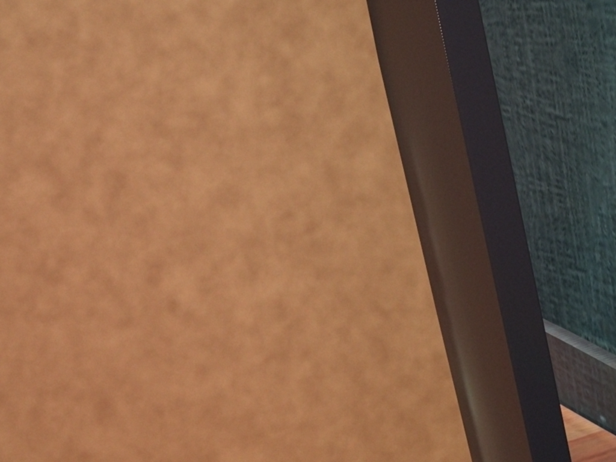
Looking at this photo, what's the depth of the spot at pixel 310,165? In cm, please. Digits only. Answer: 48.8
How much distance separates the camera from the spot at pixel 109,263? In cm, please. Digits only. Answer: 47.7
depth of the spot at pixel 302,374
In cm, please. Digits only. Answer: 49.6
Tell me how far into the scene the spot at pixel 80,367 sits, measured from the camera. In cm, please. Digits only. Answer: 47.9
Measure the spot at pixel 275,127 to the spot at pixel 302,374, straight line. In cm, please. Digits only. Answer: 6.2
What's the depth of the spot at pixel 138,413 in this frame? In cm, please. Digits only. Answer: 48.5
